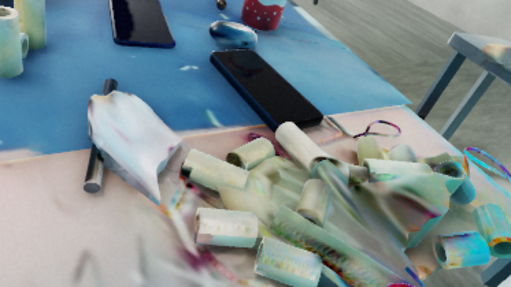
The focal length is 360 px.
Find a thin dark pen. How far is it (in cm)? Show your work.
Position in the image: (96, 178)
Endpoints: (91, 193), (97, 149)
Size in pixels = √((97 - 91)² + (193 - 149)²) = 44 px
Physical size ≈ 3.5 cm
Distance from the camera = focal length · physical size / size in pixels = 360 · 3.5 / 44 = 28.6 cm
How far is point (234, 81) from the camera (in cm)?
42.2
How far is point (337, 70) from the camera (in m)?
0.544
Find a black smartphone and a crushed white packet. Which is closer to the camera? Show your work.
Black smartphone: at (137, 12), depth ≈ 51.3 cm
Crushed white packet: at (126, 127), depth ≈ 30.2 cm
Compare the depths: 30.2 < 51.3
Answer: crushed white packet
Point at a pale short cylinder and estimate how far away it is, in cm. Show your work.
Position in the image: (219, 174)
Endpoints: (185, 161), (244, 185)
Size in pixels = √((244 - 185)² + (185 - 161)²) = 64 px
Physical size ≈ 5.0 cm
Distance from the camera = focal length · physical size / size in pixels = 360 · 5.0 / 64 = 28.1 cm
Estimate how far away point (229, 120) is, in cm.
37.5
